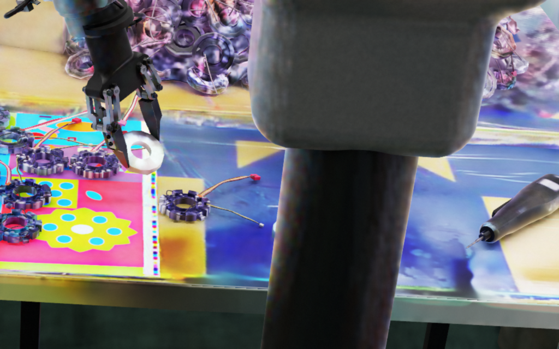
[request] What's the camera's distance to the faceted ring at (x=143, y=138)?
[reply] 178 centimeters
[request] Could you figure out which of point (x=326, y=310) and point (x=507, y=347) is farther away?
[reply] point (x=507, y=347)
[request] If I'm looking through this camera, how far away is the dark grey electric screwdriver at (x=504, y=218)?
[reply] 179 centimeters
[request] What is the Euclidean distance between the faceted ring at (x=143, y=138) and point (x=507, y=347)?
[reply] 123 centimeters
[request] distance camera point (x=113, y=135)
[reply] 172 centimeters
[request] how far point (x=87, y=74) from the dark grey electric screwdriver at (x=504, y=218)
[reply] 63 centimeters
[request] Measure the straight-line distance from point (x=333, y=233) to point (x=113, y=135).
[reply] 44 centimeters
